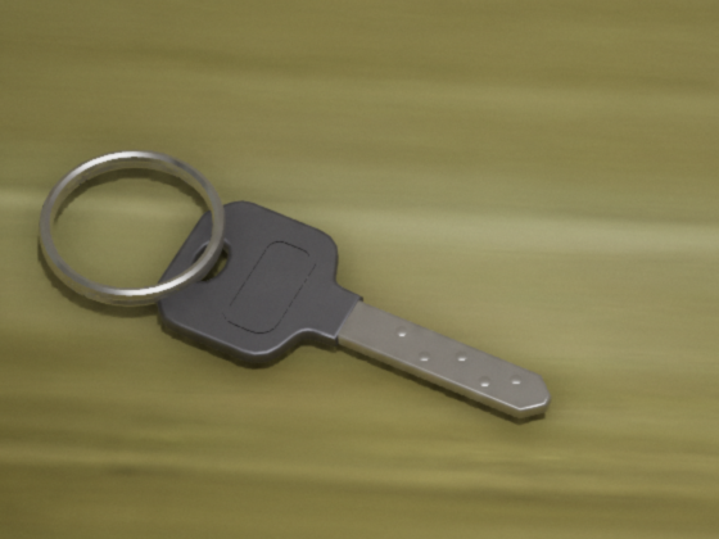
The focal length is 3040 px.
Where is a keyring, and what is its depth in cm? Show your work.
Position in the image: (284, 309)
Edges: (49, 193), (552, 398)
Span in the image = sqrt((552 - 49)^2 + (398 - 193)^2) = 543 px
True span: about 8.5 cm
Distance from the camera = focal length * true span / span in the image = 3040 * 8.5 / 543 = 47.6 cm
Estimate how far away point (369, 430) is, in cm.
45.1
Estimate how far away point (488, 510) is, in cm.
44.4
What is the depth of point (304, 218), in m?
0.471
